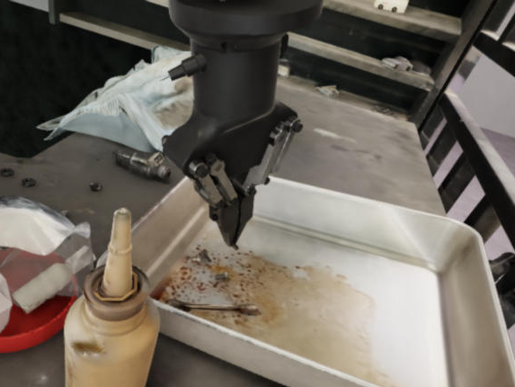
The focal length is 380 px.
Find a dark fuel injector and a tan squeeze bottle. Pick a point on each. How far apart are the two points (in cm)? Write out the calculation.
Dark fuel injector: at (133, 160), depth ≈ 44.7 cm
Tan squeeze bottle: at (120, 365), depth ≈ 18.1 cm
Gap across the image ≈ 14.3 cm
Depth gap = 44.7 − 18.1 = 26.6 cm
Total distance = √(gap across the image² + depth gap²) = √(14.3² + 26.6²) = 30.2 cm
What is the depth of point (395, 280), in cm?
34.0
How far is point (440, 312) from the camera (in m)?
0.31
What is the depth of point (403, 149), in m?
0.68
